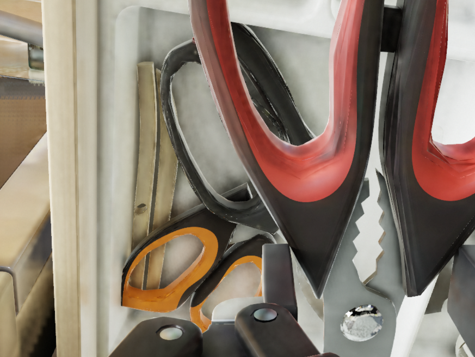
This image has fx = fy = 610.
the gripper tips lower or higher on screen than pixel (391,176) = lower
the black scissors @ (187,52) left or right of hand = left
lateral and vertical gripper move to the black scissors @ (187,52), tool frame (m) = left: 0.062, up: 0.046
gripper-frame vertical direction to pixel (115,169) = down
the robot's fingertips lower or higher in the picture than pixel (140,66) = lower
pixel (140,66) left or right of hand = left
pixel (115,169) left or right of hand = left
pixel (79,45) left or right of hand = left
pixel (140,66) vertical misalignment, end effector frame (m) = up: 0.036
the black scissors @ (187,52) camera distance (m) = 0.289
